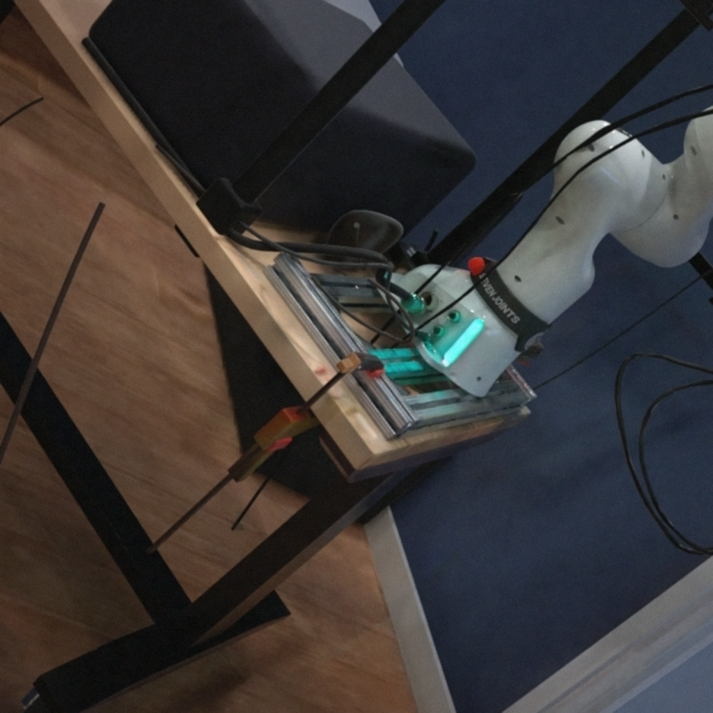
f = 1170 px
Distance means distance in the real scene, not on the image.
> Can you estimate how far the spot at pixel (472, 288) is from the spot at pixel (436, 578)?
It comes to 1.2m.
> The spot at pixel (107, 555) to the spot at pixel (384, 177), how far?
0.9m
> Along the viewing direction, how far away is the spot at pixel (433, 703)?
2.5m or so.
> Looking at this photo, what's the depth of the spot at pixel (324, 313)?
I'd say 1.5m.
